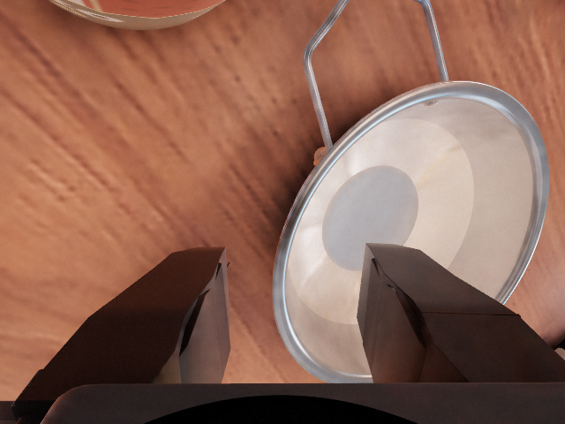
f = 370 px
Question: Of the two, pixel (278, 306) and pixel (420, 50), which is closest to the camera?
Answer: pixel (278, 306)

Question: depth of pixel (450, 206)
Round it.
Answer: 14 cm

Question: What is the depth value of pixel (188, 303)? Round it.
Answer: 6 cm

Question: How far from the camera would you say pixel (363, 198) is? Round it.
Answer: 13 cm

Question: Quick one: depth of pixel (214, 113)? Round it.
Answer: 10 cm

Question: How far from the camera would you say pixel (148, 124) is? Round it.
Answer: 10 cm

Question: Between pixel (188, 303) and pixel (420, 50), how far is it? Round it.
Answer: 11 cm

